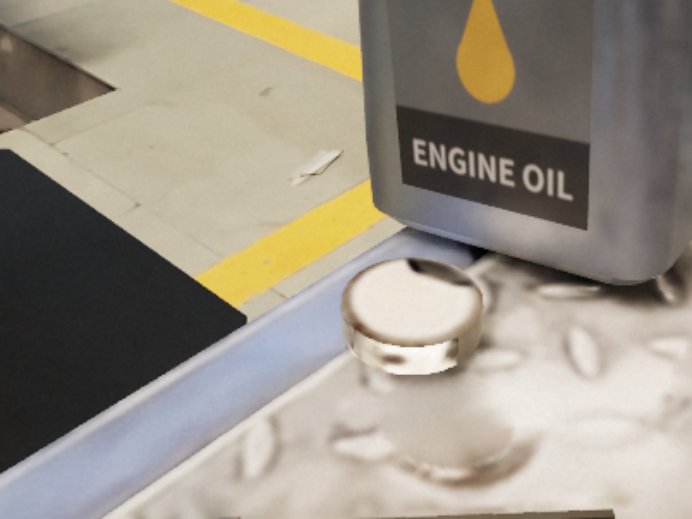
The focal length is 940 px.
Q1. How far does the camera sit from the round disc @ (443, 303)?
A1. 284 mm

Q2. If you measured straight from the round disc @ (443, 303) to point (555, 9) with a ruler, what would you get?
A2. 92 mm

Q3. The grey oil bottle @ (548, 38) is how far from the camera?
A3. 263 mm

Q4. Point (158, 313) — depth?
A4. 927 mm

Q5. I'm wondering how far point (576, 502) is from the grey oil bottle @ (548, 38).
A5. 127 mm

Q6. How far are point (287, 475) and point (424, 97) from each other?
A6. 128 mm

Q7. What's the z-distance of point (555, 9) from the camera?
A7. 257 mm

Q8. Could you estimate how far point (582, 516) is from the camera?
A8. 227 mm

